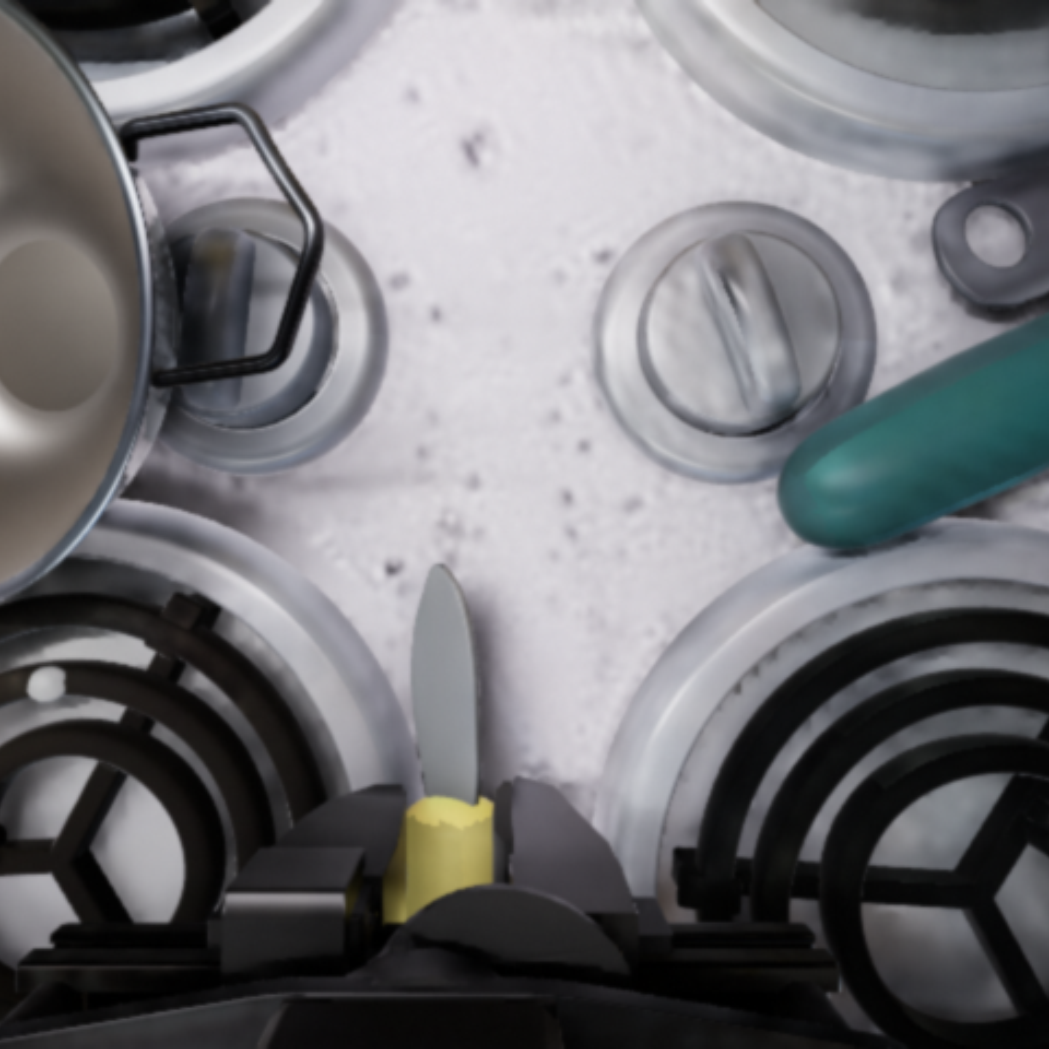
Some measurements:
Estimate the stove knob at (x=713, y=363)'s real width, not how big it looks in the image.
Approximately 3.7 cm
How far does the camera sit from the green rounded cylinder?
Approximately 12.5 cm
